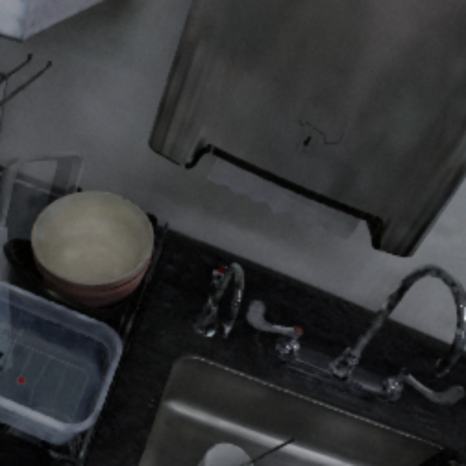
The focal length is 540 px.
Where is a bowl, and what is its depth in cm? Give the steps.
Pixel: (119, 232)
Opposite edges: (31, 240), (153, 240)
Span in pixels = 153 - 31 = 122 px
True span: about 15.2 cm
Depth = focal length * true span / span in pixels = 540 * 15.2 / 122 = 67.3 cm
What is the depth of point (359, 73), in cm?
44.0
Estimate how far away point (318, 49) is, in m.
0.437
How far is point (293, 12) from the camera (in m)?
0.425
